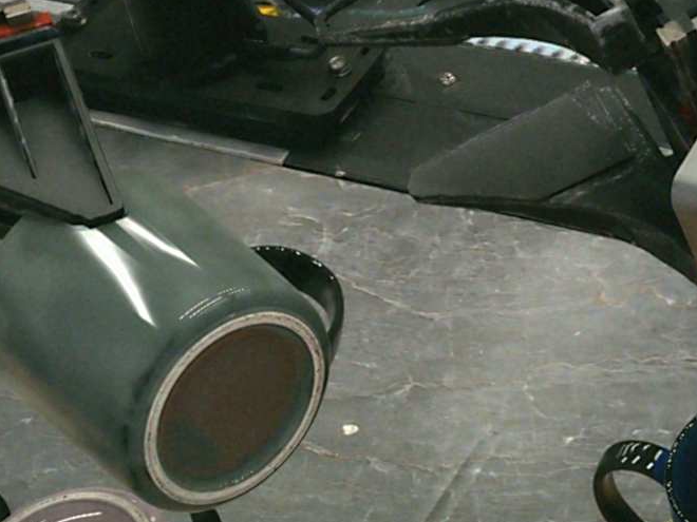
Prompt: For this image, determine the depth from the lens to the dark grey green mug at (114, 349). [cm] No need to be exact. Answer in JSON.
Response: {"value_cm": 73}

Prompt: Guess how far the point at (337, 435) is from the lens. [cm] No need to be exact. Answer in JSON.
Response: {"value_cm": 102}

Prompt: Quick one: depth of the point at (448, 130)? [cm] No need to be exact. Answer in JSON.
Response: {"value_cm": 117}

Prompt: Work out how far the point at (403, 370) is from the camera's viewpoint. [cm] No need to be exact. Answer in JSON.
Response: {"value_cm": 105}

